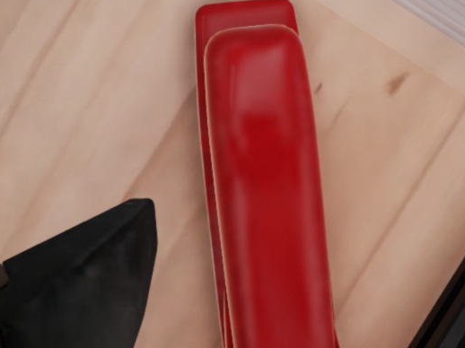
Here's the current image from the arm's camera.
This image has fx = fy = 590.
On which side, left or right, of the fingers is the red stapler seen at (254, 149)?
Left.
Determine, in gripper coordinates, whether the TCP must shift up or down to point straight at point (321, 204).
Down.
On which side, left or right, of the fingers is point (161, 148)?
Left.
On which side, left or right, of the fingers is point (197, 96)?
Left.
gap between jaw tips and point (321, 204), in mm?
73 millimetres.
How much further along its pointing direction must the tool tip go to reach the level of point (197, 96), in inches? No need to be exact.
5 inches.
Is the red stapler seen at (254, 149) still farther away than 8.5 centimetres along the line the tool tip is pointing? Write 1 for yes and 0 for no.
0
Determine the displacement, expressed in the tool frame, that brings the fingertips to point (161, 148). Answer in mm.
Left by 58 millimetres, then down by 29 millimetres, then forward by 119 millimetres.
